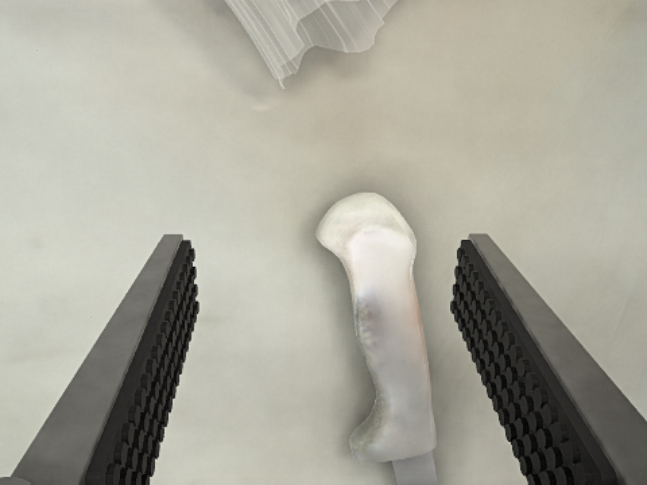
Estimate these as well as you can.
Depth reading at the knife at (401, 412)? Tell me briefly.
Seen from the camera, the knife at (401, 412) lies at a depth of 10.9 in.

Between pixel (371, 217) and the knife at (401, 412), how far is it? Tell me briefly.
The knife at (401, 412) and pixel (371, 217) are 3.7 in apart.

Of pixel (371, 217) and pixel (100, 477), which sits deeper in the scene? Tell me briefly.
Depth comparison of pixel (371, 217) and pixel (100, 477): the farther is pixel (371, 217).

